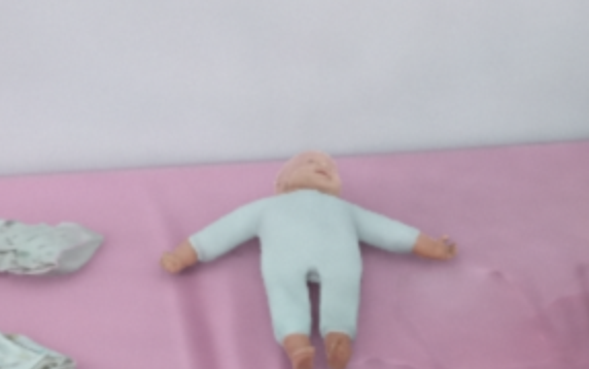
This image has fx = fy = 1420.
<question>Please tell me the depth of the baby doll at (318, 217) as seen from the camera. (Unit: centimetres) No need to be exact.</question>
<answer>226 centimeters.</answer>
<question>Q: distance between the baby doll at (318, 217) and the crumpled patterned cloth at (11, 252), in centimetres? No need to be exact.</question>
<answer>Estimated: 49 centimeters.</answer>
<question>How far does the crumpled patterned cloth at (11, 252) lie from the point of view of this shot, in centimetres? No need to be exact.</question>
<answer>Looks like 229 centimeters.</answer>
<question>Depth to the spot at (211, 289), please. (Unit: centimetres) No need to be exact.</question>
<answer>224 centimeters, roughly.</answer>
